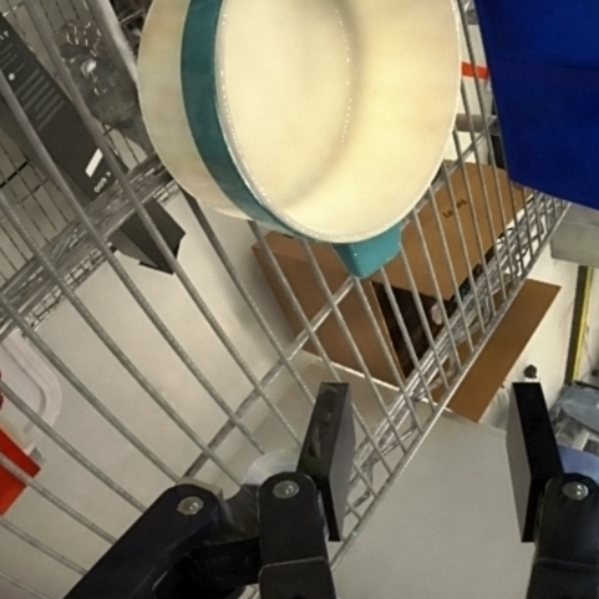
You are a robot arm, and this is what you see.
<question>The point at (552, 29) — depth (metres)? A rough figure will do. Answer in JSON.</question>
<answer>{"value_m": 0.28}</answer>
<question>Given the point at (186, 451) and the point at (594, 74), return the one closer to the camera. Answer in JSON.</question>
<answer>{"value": "point at (594, 74)"}</answer>
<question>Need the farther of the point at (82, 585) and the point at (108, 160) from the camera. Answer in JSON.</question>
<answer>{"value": "point at (108, 160)"}</answer>
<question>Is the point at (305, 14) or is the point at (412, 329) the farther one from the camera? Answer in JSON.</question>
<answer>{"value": "point at (412, 329)"}</answer>
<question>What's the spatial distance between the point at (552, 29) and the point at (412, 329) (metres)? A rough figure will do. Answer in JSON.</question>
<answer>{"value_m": 0.94}</answer>
